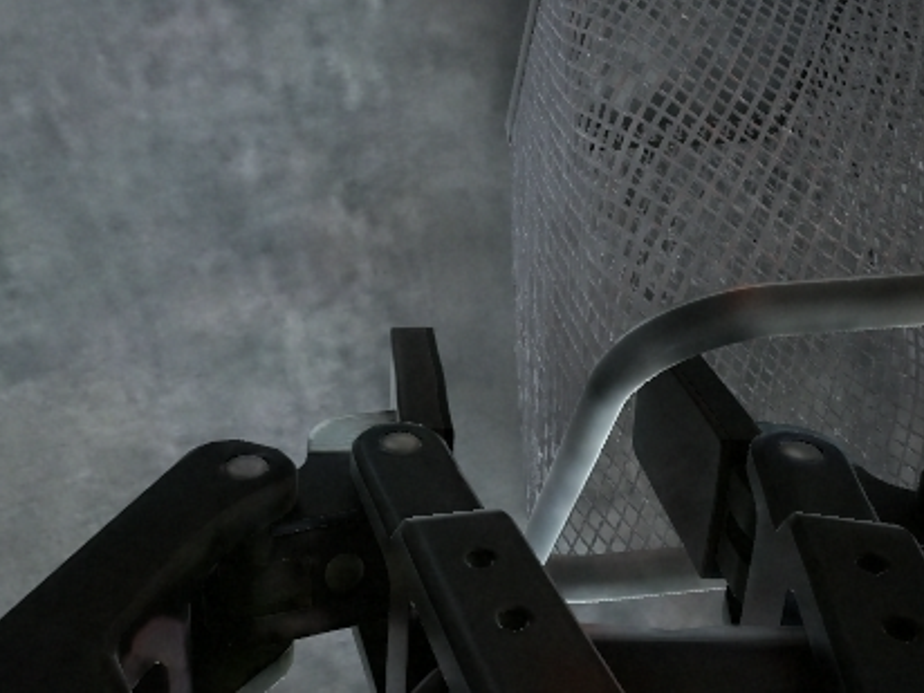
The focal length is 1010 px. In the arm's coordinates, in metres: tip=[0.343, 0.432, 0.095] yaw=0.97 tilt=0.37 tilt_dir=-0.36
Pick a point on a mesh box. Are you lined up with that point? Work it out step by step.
Mesh box: at (624, 61)
Where the gripper would land: (450, 112)
Gap right in the image ≈ 0.039 m
Gap up in the image ≈ 0.014 m
Image right, in the arm's axes = (cos(yaw), sin(yaw)) = (cos(0.97), sin(0.97)) = (0.565, 0.825)
Image up, in the arm's axes = (-sin(yaw), cos(yaw)) = (-0.825, 0.565)
Move = gap right × image right + gap up × image up = 0.039 × (0.565, 0.825) + 0.014 × (-0.825, 0.565) = (0.010, 0.040) m
New position = tip + move = (0.343, 0.432) + (0.010, 0.040) = (0.353, 0.472) m
Length of the move = √(0.010² + 0.040²) = 0.041 m
Lined up (within 0.02 m)? 0.041 ≥ 0.02, so no
